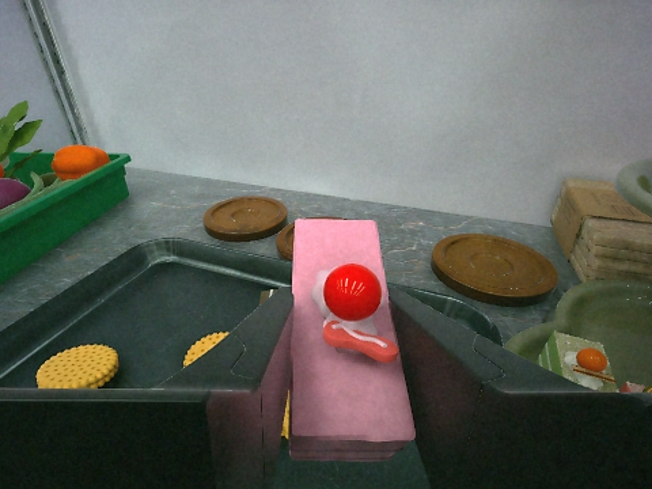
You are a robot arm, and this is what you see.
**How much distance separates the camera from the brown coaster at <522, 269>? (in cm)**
34.7cm

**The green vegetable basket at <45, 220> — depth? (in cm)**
36.9cm

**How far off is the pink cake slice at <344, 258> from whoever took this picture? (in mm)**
104mm

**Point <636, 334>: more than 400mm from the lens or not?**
no

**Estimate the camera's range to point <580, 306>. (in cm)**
30.2cm

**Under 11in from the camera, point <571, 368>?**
yes

